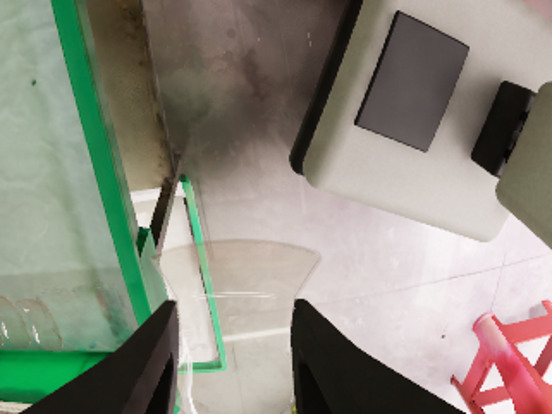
### what depth is the spot at pixel (57,160) at
330 mm

### I want to know how far the spot at pixel (57,160) is from the spot at pixel (549,71).
825 mm

### Quick one: depth of the spot at pixel (222,236)?
971 mm

### What depth does the camera see the spot at pixel (12,356) at?
429 mm

### Has the spot at pixel (549,71) got more than 400 mm of space between it and the camera? Yes or no?
Yes

